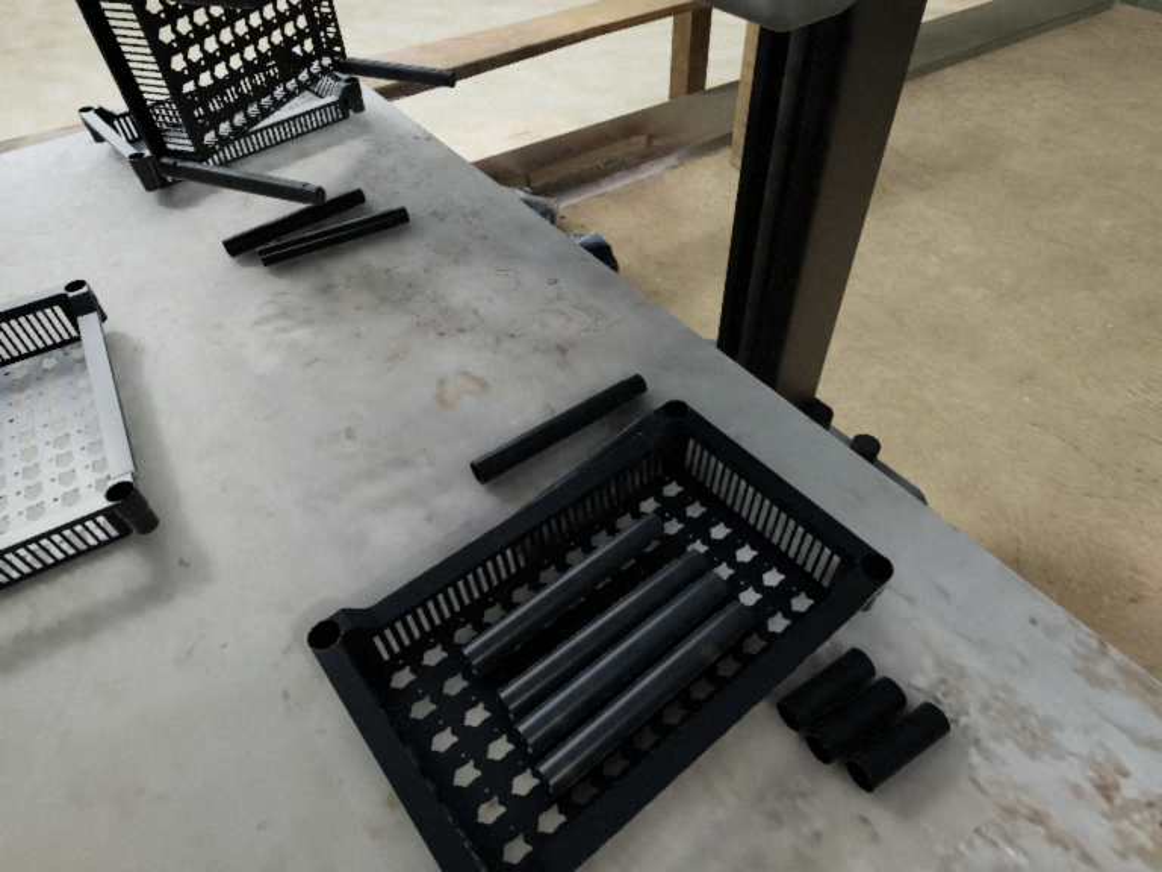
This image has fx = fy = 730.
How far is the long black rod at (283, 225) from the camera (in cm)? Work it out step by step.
True size ≈ 13.9 cm
Opposite edges: (225, 249), (364, 194)
Size in the image = sqrt((364 - 225)^2 + (249 - 194)^2) = 149 px
Distance = focal length * true size / size in the image = 730 * 13.9 / 149 = 68.1 cm
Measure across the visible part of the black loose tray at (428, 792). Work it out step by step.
True size ≈ 25.6 cm
Opposite edges: (390, 782), (822, 509)
Size in the image = sqrt((822 - 390)^2 + (782 - 509)^2) = 511 px
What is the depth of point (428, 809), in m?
0.309
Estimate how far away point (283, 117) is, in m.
0.788
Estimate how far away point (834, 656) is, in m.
0.394
